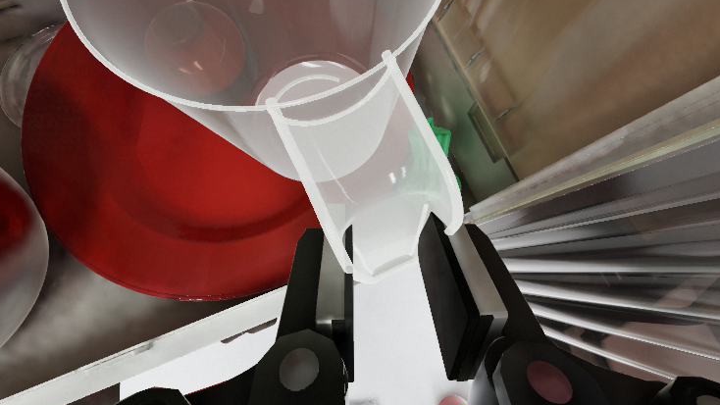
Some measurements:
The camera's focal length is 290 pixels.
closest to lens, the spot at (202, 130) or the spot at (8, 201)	The spot at (8, 201).
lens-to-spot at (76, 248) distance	172 mm.
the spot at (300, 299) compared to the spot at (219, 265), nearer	The spot at (300, 299).
